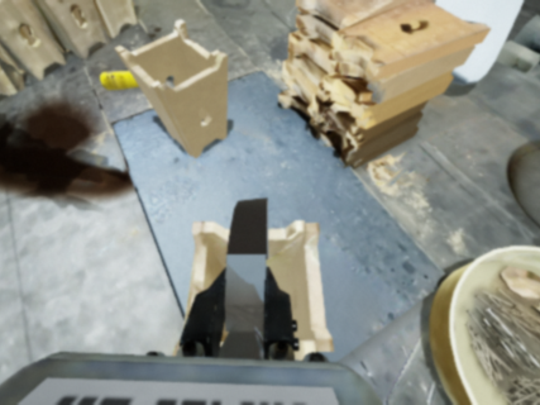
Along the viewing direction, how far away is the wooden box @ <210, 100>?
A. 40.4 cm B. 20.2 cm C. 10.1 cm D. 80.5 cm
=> A.
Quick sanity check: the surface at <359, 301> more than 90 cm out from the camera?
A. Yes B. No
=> B.
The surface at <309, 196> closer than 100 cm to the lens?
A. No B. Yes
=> B.
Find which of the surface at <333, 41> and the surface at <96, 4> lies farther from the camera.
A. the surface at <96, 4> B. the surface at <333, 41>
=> A.
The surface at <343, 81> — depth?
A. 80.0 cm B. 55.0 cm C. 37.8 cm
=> C.
